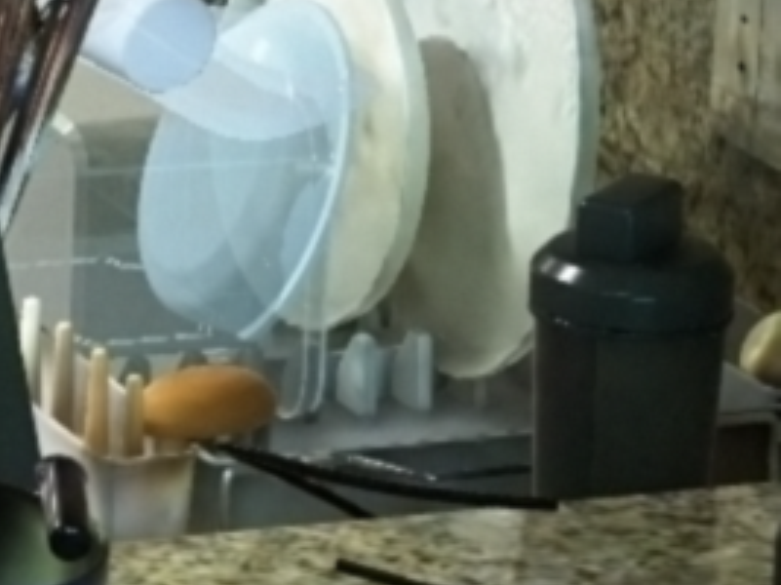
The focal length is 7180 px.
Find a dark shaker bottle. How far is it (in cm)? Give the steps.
Position in the image: (601, 416)
Edge pixels: (532, 339), (724, 333)
Span in the image = sqrt((724 - 532)**2 + (339 - 333)**2) = 192 px
Actual span ~ 8.4 cm
Distance = focal length * actual span / span in the image = 7180 * 8.4 / 192 = 314.1 cm
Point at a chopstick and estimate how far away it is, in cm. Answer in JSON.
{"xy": [45, 36], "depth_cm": 333.5}
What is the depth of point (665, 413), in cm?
314.8
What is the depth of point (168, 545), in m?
3.04
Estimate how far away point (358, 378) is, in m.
3.52
